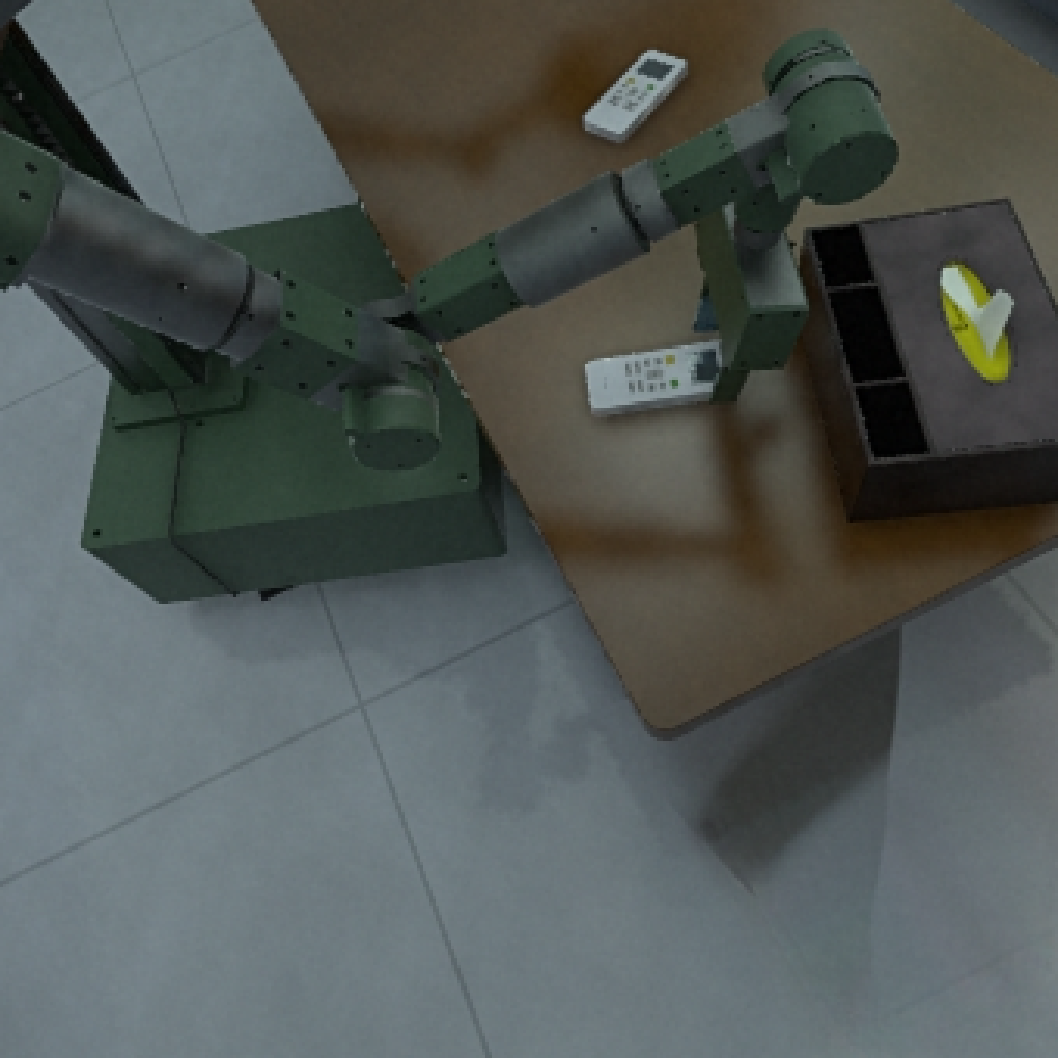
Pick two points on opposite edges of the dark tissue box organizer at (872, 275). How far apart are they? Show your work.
Actual span ~ 25.1 cm
Edge pixels: (931, 209), (977, 509)
Span in the image = sqrt((977 - 931)**2 + (509 - 209)**2) = 304 px
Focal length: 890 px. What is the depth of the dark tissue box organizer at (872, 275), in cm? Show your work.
Depth = focal length * actual span / span in the image = 890 * 25.1 / 304 = 73.5 cm
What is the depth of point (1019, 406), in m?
0.641
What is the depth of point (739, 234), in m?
0.655
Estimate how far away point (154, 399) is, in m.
1.186
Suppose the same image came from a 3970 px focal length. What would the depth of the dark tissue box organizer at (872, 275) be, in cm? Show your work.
Depth = focal length * actual span / span in the image = 3970 * 25.1 / 304 = 327.8 cm
